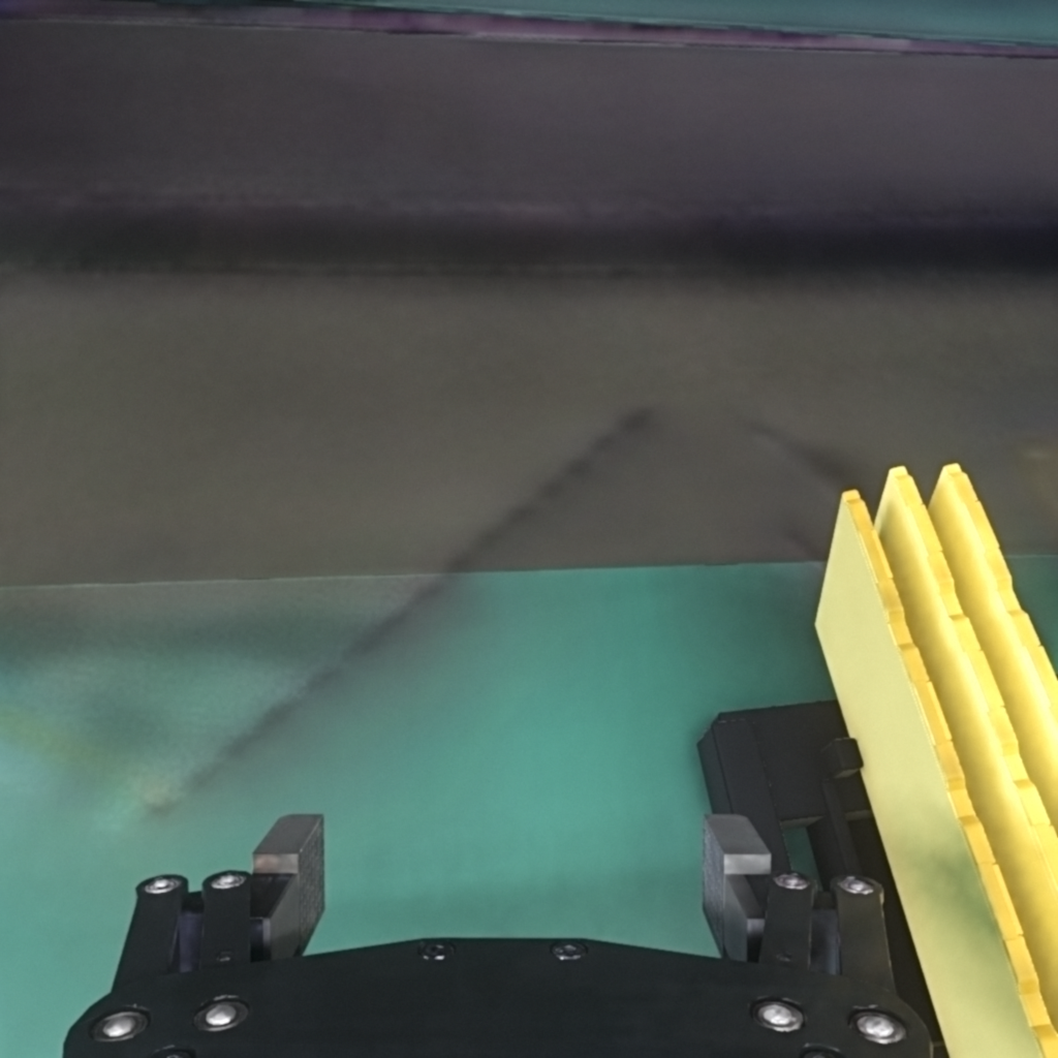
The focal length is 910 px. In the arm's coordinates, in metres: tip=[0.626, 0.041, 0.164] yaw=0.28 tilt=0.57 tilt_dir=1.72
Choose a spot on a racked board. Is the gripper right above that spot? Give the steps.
Racked board: at (982, 1019)
Where the gripper would land: (479, 945)
Gap right in the picture ≈ 0.126 m
Gap up in the picture ≈ -0.023 m
Picture right, in the arm's axes = (cos(yaw), sin(yaw)) = (cos(0.28), sin(0.28)) = (0.961, 0.276)
Picture up, in the arm's axes = (-sin(yaw), cos(yaw)) = (-0.276, 0.961)
Move = gap right · picture right + gap up · picture up = 0.126 · (0.961, 0.276) + (-0.023) · (-0.276, 0.961) = (0.127, 0.013) m
New position = tip + move = (0.626, 0.041) + (0.127, 0.013) = (0.753, 0.054) m
Length of the move = √(0.127² + 0.013²) = 0.128 m
Lined up (within 0.02 m)? 0.128 ≥ 0.02, so no
